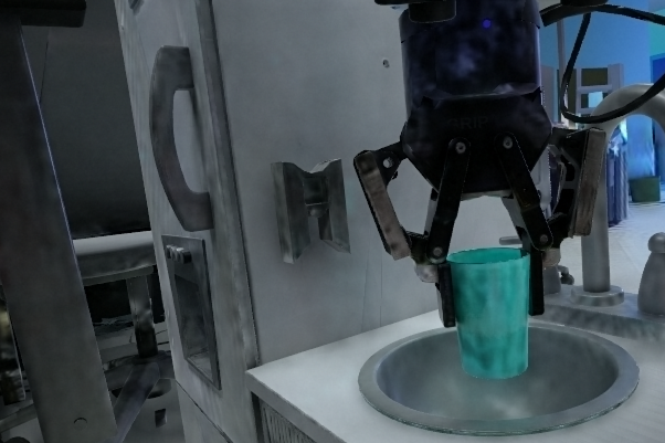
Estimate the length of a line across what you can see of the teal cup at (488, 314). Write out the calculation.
Physical size ≈ 8.0 cm
Opposite edges: (488, 247), (488, 378)
Size in pixels = 378 − 247 = 131 px
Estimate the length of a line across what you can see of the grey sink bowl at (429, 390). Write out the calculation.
Physical size ≈ 15.6 cm
Opposite edges: (359, 387), (639, 373)
Size in pixels = √((639 − 359)² + (387 − 373)²) = 280 px
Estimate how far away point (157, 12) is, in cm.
38.6
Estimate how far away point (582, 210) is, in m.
0.28
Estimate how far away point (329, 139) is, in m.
0.37
